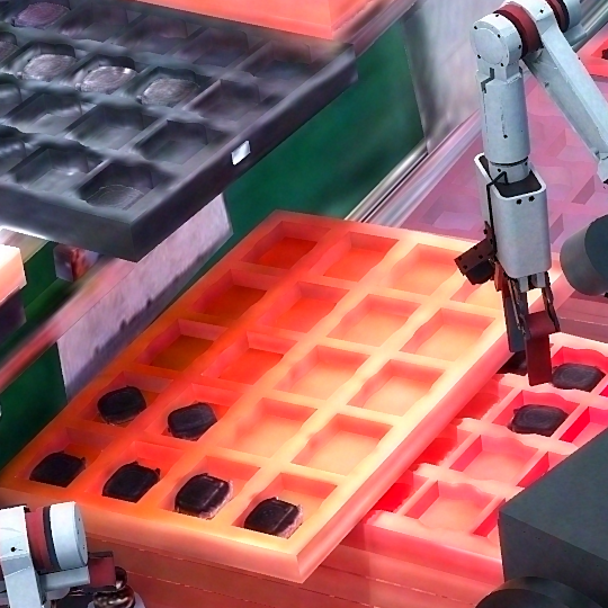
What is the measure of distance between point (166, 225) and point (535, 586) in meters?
0.701

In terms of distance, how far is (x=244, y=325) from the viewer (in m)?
3.050

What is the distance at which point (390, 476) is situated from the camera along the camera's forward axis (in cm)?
283.3

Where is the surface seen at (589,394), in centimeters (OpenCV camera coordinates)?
(25.8, 8.2, 294.3)

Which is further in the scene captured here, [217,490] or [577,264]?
[217,490]

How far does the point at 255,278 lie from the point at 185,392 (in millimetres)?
206

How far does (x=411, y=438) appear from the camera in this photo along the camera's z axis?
2.854m

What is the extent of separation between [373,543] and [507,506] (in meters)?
0.737

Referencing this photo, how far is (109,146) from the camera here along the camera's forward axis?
2.753 m

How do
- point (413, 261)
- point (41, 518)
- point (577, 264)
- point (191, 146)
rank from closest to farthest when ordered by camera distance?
point (577, 264) < point (41, 518) < point (191, 146) < point (413, 261)

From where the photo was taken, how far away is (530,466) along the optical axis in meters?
2.856

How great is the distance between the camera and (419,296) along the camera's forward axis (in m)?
3.045

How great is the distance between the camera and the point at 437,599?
2815mm

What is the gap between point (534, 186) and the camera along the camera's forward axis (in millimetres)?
2766

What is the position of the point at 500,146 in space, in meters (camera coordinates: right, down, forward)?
(0.166, -0.133, 2.755)

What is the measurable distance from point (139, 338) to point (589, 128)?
544mm

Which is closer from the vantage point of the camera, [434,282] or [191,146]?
[191,146]

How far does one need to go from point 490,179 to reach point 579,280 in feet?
2.495

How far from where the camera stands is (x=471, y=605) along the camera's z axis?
9.177 feet

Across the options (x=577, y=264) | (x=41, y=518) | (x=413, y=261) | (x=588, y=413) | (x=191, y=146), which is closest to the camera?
(x=577, y=264)

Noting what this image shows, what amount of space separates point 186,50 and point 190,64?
3.9cm

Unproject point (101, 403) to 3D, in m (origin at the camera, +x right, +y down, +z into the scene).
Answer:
(-0.186, 0.092, 2.992)

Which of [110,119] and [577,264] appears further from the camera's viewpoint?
[110,119]
